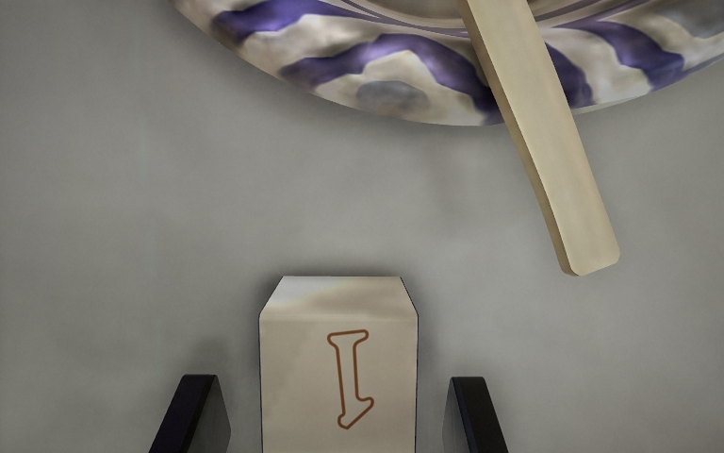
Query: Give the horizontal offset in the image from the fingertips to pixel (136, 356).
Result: Left by 5.4 centimeters
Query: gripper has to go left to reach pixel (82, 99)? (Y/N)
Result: Y
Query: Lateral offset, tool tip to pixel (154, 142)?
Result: Left by 4.6 centimeters
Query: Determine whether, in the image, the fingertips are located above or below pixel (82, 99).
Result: Below
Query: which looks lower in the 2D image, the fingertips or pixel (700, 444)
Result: Pixel (700, 444)
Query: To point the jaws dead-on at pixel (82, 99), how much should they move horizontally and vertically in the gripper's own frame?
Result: Left by 6.3 centimeters, up by 5.5 centimeters
